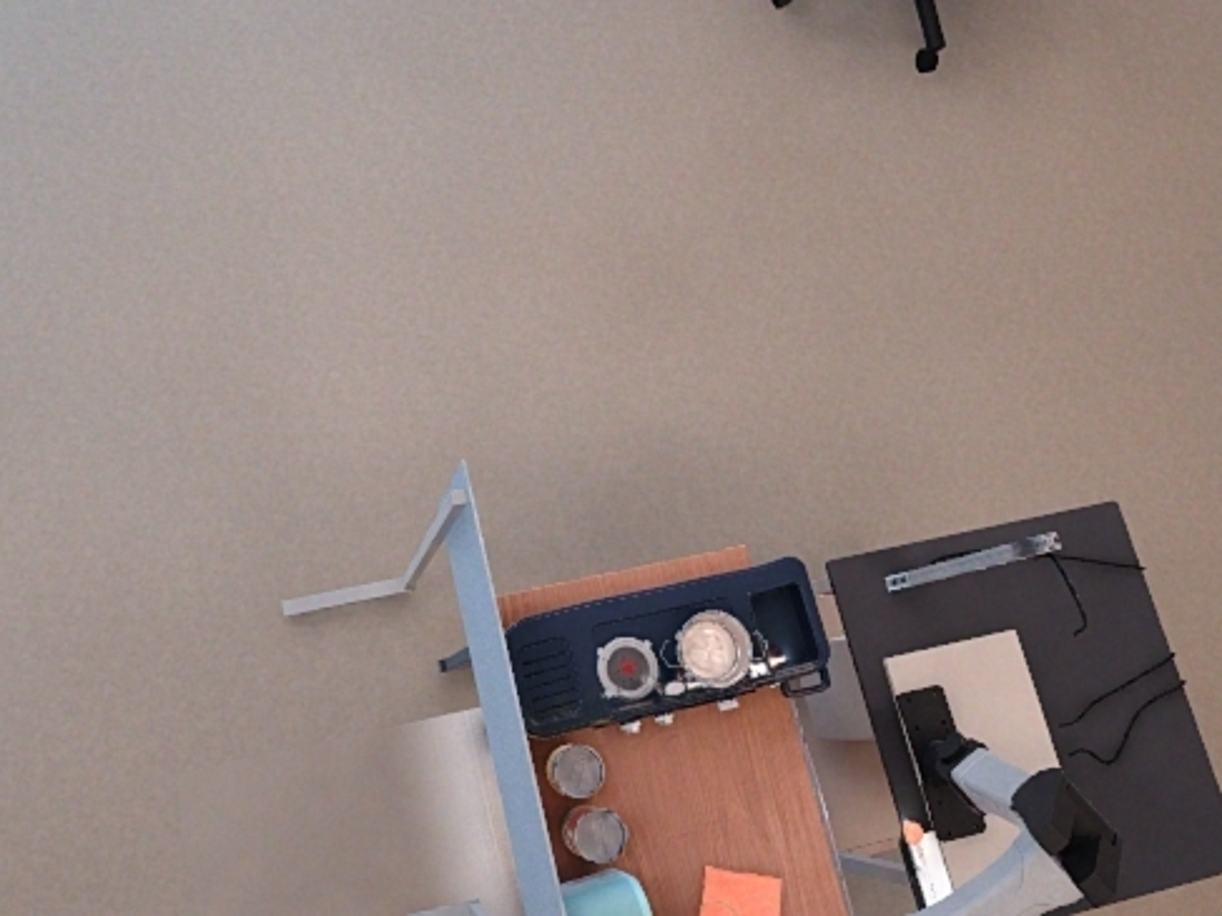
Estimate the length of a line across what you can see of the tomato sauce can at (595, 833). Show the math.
Actual size: about 8.9 cm
Edges: (565, 818), (624, 848)
Apparent size = sqrt((624 - 565)^2 + (848 - 818)^2) = 66 px
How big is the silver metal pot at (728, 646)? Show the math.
Actual size: about 9.6 cm
Edges: (682, 632), (749, 666)
Apparent size = sqrt((749 - 682)^2 + (666 - 632)^2) = 75 px
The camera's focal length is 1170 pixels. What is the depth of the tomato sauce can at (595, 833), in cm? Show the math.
Distance = focal length * actual size / apparent size = 1170 * 8.9 / 66 = 157.8 cm
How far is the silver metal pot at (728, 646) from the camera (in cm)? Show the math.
Distance = focal length * actual size / apparent size = 1170 * 9.6 / 75 = 149.8 cm
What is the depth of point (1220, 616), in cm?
248.7
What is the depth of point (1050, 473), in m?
2.53
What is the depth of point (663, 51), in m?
2.71
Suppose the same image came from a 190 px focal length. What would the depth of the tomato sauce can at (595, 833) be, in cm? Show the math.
Distance = focal length * actual size / apparent size = 190 * 8.9 / 66 = 25.6 cm
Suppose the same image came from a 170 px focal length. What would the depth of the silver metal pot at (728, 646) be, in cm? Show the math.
Distance = focal length * actual size / apparent size = 170 * 9.6 / 75 = 21.8 cm
